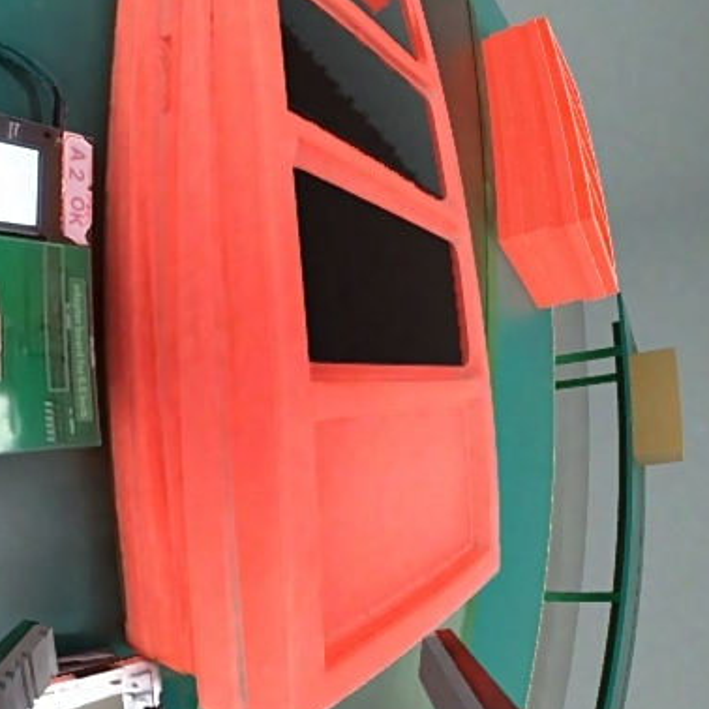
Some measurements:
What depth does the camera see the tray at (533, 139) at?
The camera is 75.9 centimeters from the tray at (533, 139).
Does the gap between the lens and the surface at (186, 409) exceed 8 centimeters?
yes
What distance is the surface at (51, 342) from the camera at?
The depth is 17.2 centimeters.
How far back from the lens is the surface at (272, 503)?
Around 16.7 centimeters.
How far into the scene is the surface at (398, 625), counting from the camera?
Its depth is about 22.1 centimeters.
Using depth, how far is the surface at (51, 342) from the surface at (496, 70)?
My estimate is 92.5 centimeters.
